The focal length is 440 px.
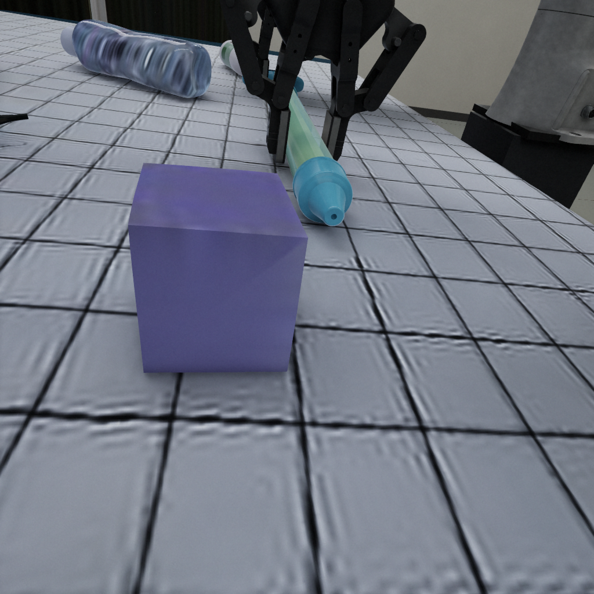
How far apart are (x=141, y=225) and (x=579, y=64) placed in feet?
2.19

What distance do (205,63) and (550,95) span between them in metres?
0.46

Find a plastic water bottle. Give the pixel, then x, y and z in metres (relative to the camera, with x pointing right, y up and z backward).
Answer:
(98, 51), at (-0.216, 0.266, -0.476)

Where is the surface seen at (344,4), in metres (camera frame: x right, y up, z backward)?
(0.029, 0.174, -0.262)

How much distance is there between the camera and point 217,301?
0.429 ft

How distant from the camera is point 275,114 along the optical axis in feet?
1.00

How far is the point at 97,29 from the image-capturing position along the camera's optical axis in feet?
1.55

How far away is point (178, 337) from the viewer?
0.448 ft

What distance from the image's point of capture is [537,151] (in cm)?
61.7

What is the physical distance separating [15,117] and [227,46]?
46.7 cm

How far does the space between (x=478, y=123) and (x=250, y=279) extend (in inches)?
27.10

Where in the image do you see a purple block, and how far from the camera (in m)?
(199, 222), 0.120 m

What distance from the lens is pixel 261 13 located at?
0.49 m

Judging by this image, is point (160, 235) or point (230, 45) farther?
point (230, 45)

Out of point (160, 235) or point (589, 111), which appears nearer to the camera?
point (160, 235)

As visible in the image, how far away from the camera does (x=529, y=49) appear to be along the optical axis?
23.65 inches

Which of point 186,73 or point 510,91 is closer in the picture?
point 186,73

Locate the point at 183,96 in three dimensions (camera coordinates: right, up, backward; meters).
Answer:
(-0.120, 0.213, -0.465)

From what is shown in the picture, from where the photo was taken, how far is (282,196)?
0.15 metres
